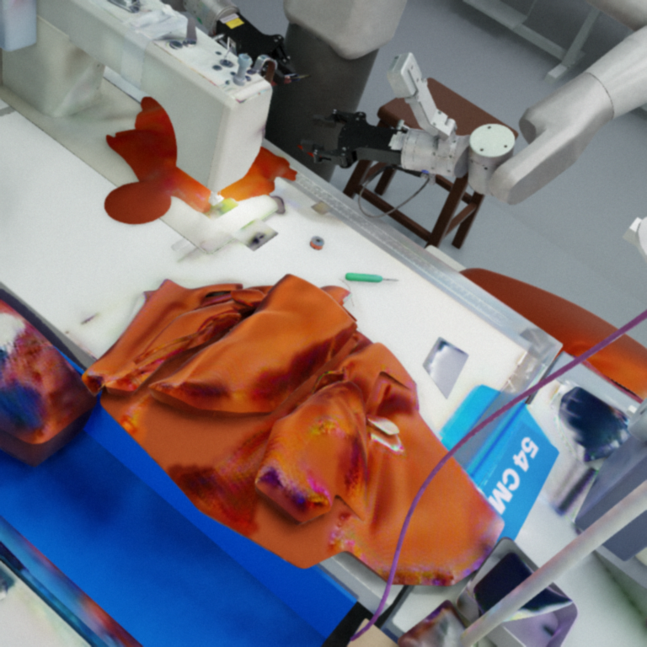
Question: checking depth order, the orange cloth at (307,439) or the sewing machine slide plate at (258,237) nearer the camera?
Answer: The orange cloth is the nearer one.

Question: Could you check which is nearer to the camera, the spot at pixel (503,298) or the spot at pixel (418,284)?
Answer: The closer one is the spot at pixel (418,284).

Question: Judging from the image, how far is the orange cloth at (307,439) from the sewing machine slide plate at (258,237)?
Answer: roughly 40.8 centimetres

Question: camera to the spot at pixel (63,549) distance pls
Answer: About 87.2 centimetres from the camera.

